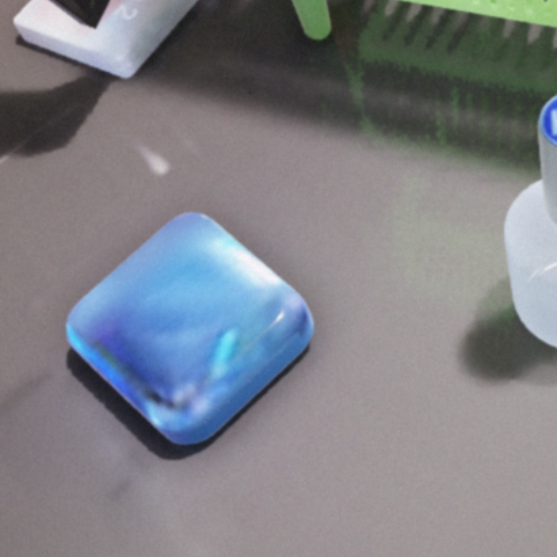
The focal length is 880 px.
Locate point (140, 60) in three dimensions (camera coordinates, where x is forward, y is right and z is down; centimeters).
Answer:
(39.8, -6.2, -9.9)

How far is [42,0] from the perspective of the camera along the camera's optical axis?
1.383ft

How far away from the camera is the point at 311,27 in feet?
1.23

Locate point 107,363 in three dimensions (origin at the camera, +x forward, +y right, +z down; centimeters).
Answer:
(29.7, -5.6, 2.8)

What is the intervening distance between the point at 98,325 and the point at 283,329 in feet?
0.21

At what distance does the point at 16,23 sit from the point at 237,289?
0.673 feet

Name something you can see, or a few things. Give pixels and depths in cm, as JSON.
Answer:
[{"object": "shiny blue block", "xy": [220, 334], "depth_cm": 28.9}]

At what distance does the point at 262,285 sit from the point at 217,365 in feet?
0.10

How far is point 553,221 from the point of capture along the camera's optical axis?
0.782 ft

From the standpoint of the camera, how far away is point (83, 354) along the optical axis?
1.005ft

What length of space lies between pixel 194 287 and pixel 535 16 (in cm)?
16.3

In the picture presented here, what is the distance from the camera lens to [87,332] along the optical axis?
30.4 cm

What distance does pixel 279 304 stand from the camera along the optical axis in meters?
0.29

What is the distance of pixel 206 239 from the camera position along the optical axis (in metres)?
0.31

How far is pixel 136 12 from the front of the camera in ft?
1.32
